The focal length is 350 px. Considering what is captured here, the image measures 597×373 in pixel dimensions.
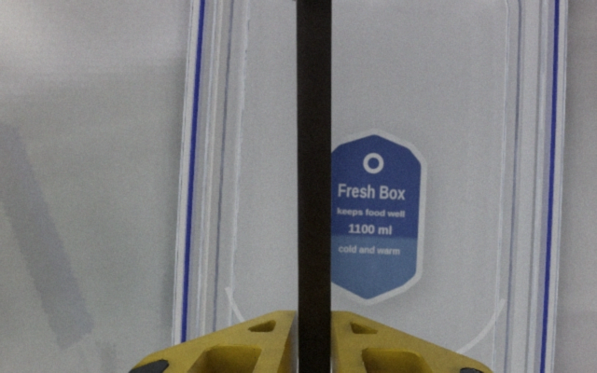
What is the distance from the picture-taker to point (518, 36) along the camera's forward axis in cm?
12.0

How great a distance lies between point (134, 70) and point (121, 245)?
0.06 m

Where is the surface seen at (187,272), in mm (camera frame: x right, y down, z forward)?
(-35, 27, 109)

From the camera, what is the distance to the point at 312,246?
0.08 metres

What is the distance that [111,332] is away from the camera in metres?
0.12

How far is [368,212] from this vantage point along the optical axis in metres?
0.11

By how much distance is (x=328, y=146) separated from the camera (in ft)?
0.26

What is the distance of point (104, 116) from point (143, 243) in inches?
1.85

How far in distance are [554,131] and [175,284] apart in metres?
0.13

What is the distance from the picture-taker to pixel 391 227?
11.4 cm

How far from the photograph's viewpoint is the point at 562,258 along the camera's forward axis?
12.8cm

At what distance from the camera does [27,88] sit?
0.401 feet

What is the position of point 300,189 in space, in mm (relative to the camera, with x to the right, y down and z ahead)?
(1, 1, 79)

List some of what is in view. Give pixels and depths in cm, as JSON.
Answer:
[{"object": "black long scoop", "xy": [311, 31], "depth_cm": 7.6}]

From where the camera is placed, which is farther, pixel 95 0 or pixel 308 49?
pixel 95 0

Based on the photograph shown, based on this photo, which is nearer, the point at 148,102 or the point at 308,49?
the point at 308,49

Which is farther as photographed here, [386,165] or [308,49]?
[386,165]
